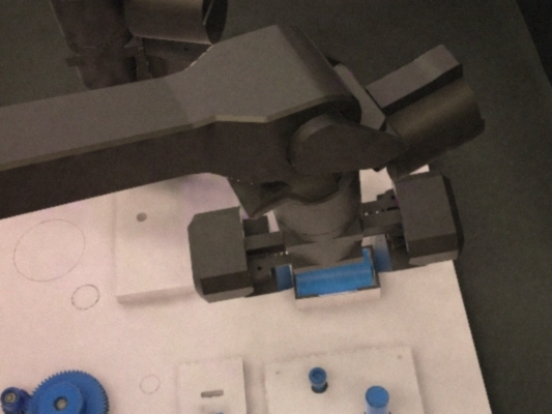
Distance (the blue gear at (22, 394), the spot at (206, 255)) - 186 mm.
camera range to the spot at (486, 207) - 715 mm.
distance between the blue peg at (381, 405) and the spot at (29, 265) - 331 mm.
